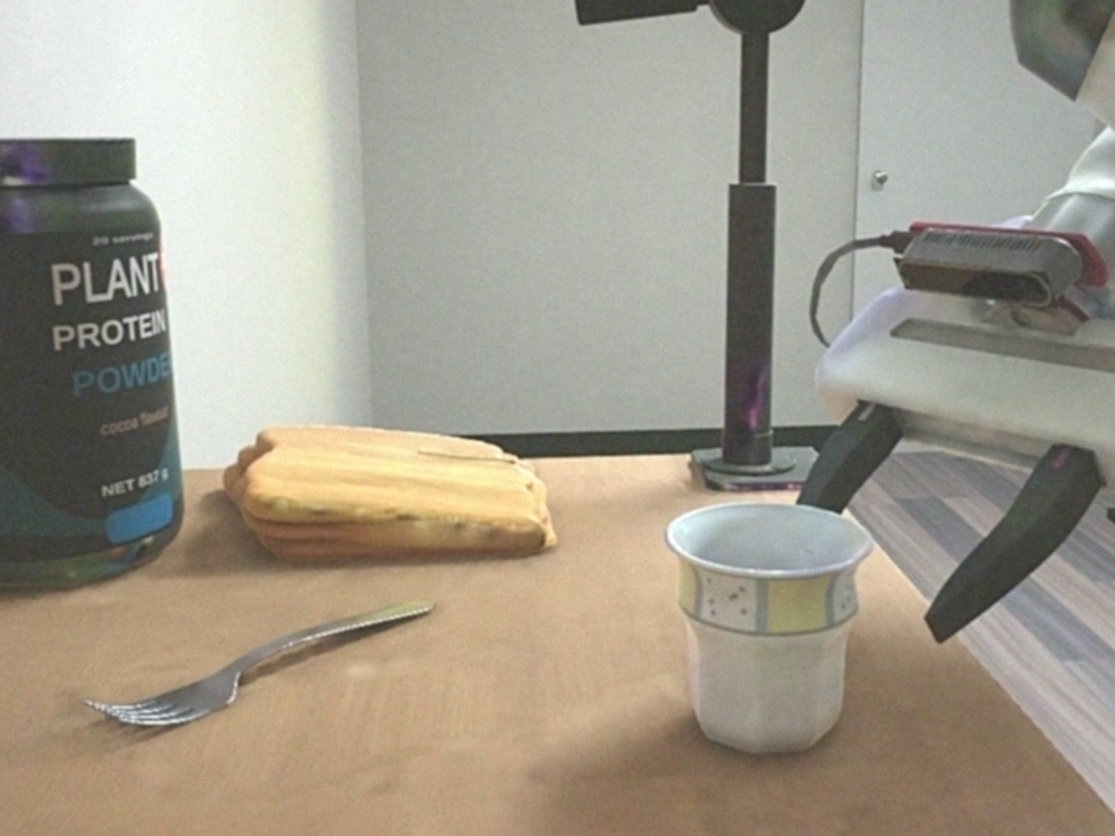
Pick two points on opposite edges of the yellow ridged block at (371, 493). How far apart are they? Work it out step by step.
True size ≈ 19.1 cm
Endpoints: (226, 493), (544, 493)
Size in pixels = 544 - 226 = 318 px
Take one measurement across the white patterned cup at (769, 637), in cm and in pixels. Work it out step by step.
True size ≈ 10.6 cm
Endpoints: (769, 502), (769, 752)
Size in pixels = 752 - 502 = 250 px
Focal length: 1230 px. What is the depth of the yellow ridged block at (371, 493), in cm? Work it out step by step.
Distance from the camera = focal length · true size / size in pixels = 1230 · 19.1 / 318 = 73.9 cm
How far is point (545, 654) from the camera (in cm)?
57.5
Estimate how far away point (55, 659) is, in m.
0.566
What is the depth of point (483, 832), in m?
0.432
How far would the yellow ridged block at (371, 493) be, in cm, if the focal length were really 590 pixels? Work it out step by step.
Distance from the camera = focal length · true size / size in pixels = 590 · 19.1 / 318 = 35.4 cm
